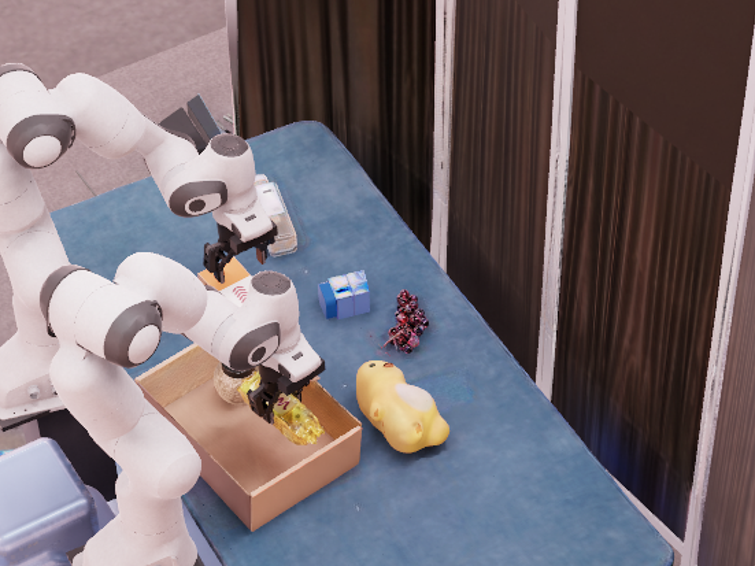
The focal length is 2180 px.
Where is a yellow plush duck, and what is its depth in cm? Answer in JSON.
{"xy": [411, 413], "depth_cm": 401.6}
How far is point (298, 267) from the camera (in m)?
4.426
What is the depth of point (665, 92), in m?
4.003
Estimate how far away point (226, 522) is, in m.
3.980
